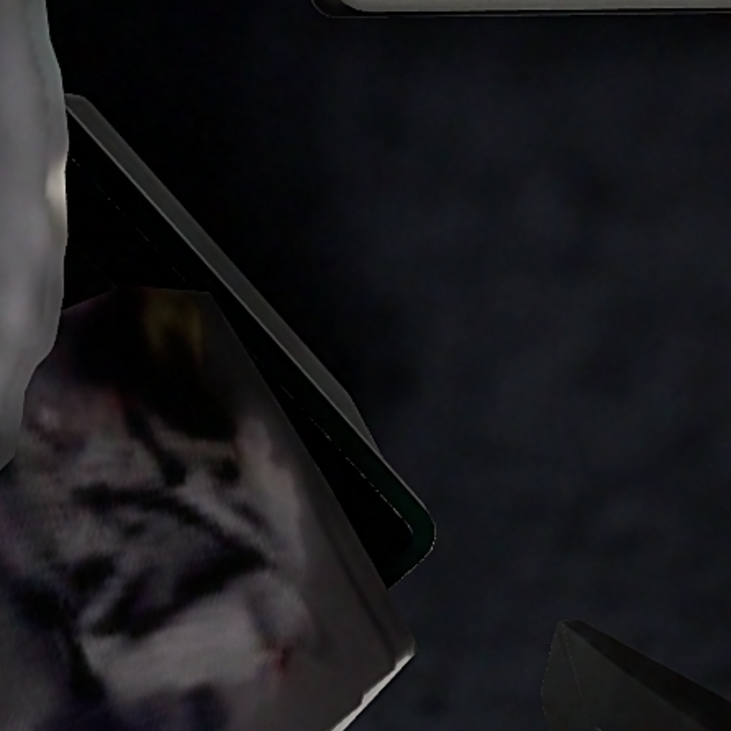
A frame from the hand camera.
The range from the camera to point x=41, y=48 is 25.3cm.
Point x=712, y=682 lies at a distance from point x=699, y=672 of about 3.0cm.
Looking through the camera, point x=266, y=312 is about 95.8cm away.
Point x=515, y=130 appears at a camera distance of 101.1cm.
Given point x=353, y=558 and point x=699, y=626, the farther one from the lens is point x=699, y=626.
